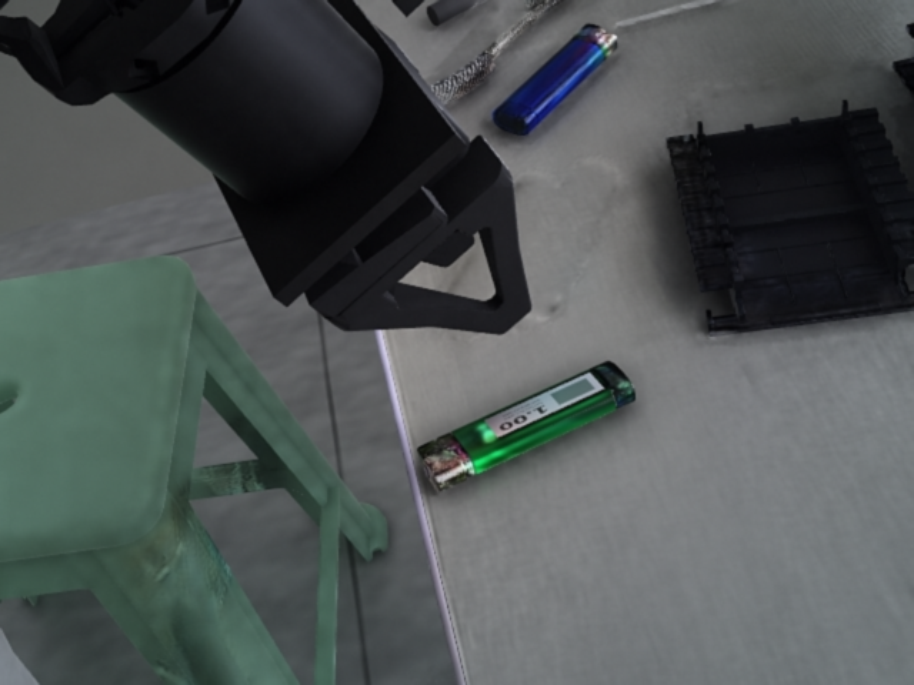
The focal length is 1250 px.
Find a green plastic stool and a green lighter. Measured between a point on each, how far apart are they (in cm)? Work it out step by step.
Green plastic stool: pixel (72, 488), depth ≈ 86.5 cm
Green lighter: pixel (493, 444), depth ≈ 47.0 cm
Offset across the image ≈ 28.6 cm
Depth offset = 86.5 - 47.0 = 39.5 cm
Total distance = √(offset across the image² + depth offset²) = √(28.6² + 39.5²) = 48.8 cm
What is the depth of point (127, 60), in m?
0.30
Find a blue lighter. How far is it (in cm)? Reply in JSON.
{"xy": [579, 52], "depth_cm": 64.0}
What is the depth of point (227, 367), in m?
1.07
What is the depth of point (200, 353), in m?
1.02
